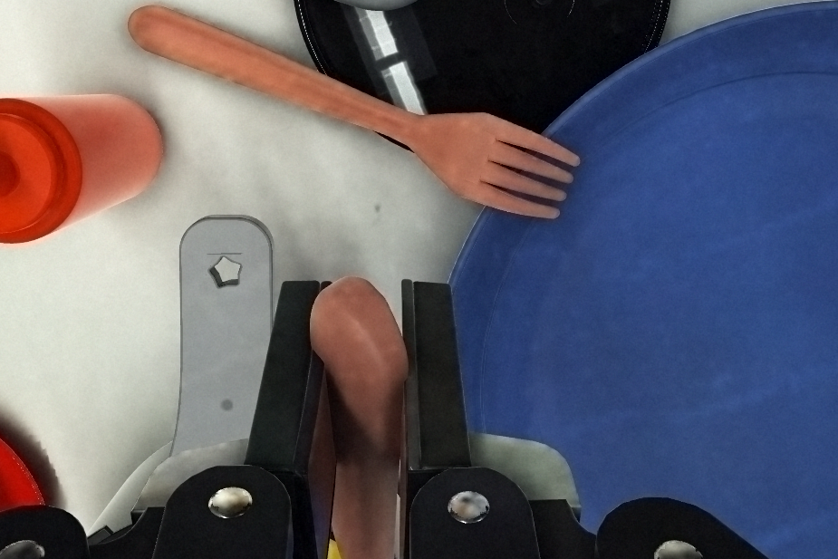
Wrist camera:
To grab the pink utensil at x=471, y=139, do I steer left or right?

Hmm, right.

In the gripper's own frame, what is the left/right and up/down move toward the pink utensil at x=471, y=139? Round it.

Go 0.02 metres right and 0.03 metres down.

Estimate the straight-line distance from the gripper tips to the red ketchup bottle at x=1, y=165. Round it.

Distance is 0.12 metres.

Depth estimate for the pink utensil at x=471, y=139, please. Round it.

About 0.27 metres from the camera.

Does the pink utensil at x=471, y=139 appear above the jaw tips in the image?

Yes.

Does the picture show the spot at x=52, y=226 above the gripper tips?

Yes.

